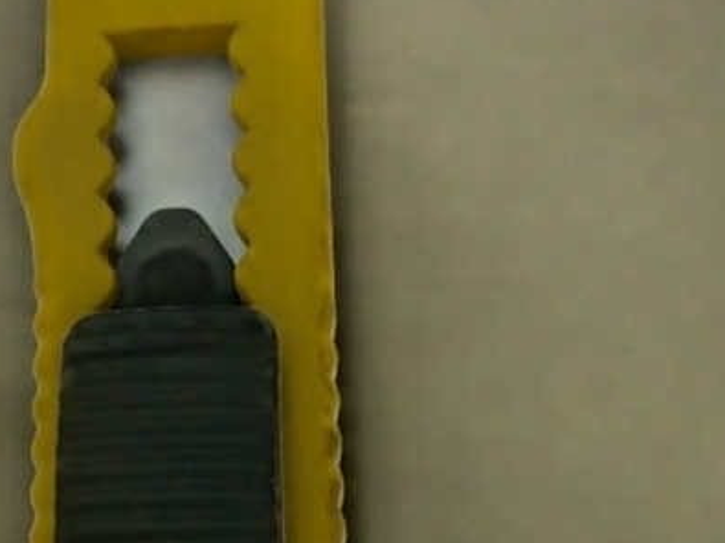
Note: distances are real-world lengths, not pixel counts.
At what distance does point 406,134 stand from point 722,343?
0.094ft

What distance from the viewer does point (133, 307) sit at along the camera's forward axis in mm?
109

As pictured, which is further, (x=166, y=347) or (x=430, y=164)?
(x=430, y=164)

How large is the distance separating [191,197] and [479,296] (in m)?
0.022

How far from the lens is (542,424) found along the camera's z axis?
0.115 meters

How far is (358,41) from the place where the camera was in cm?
12.7

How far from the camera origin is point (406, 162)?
123mm

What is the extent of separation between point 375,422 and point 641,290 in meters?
0.022

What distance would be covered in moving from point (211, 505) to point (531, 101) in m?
0.045

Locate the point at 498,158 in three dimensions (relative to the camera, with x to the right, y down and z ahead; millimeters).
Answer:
(10, -9, 123)

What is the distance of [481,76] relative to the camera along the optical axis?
0.414ft

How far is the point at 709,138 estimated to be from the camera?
0.408 ft

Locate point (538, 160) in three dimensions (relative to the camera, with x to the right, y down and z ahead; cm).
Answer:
(1.3, -0.8, 12.3)

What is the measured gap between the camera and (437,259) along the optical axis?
4.72 inches

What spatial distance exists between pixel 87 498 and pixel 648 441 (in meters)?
0.041

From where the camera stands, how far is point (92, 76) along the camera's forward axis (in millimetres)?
115

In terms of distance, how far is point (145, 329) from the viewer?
4.08 inches

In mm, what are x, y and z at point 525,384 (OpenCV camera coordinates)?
(12, 8, 116)
